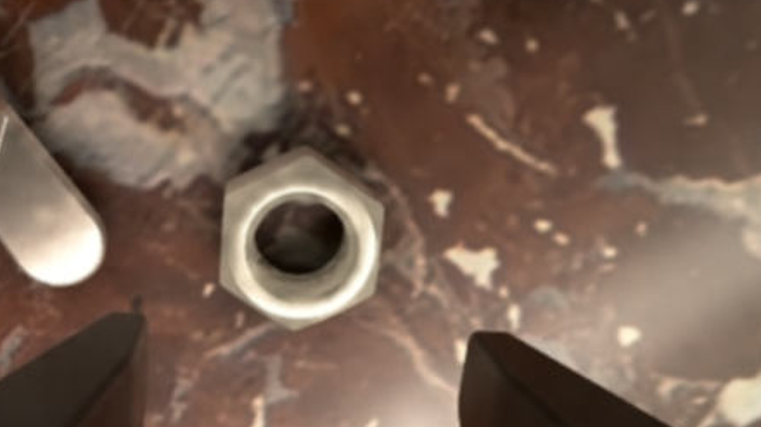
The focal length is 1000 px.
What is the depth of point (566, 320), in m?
0.17
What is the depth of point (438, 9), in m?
0.15
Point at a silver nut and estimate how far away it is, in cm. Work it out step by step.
Pixel: (287, 168)
Edge pixels: (296, 330), (307, 145)
Span in pixels = √((307 − 296)² + (330 − 145)²) = 185 px
Actual span ≈ 2.7 cm
Distance from the camera = focal length × actual span / span in pixels = 1000 × 2.7 / 185 = 14.6 cm
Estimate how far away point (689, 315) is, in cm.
16.5
